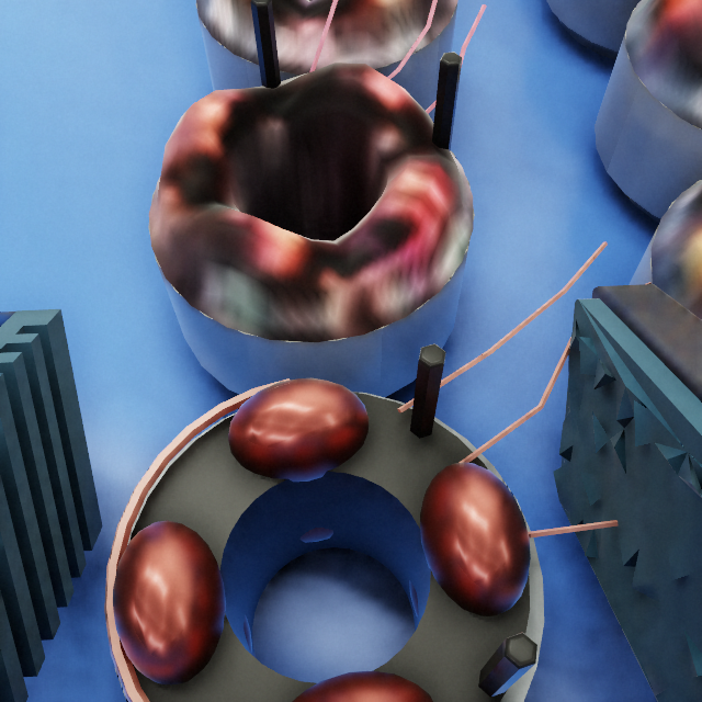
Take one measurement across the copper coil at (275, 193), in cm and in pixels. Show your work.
True size ~ 3.3 cm
Opposite edges: (155, 186), (472, 205)
Size in pixels = sqrt((472 - 155)**2 + (205 - 186)**2) = 318 px
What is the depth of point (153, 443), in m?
0.092
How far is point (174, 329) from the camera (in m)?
0.101
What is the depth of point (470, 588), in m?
0.058
